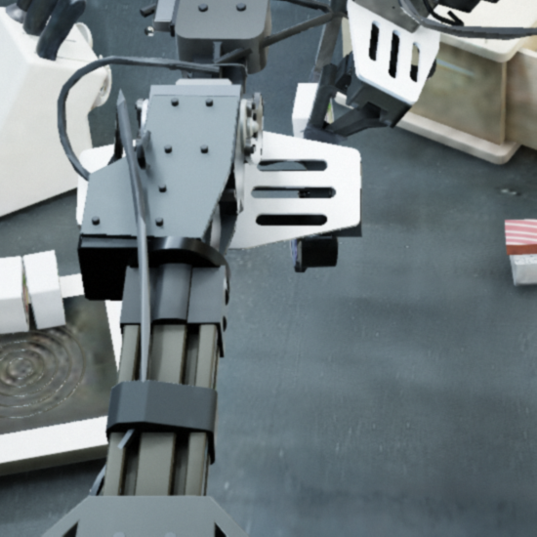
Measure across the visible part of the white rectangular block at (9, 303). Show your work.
Actual size ≈ 5.0 cm
Edge pixels: (8, 257), (10, 332)
Size in the image = sqrt((10 - 8)^2 + (332 - 257)^2) = 75 px
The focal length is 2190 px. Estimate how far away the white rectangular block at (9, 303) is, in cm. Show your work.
Distance = focal length * actual size / size in the image = 2190 * 5.0 / 75 = 146.0 cm
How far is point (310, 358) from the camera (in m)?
1.481
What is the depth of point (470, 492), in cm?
139.1
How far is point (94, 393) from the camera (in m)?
1.426
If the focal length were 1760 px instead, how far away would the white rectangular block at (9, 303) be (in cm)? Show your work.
Distance = focal length * actual size / size in the image = 1760 * 5.0 / 75 = 117.3 cm
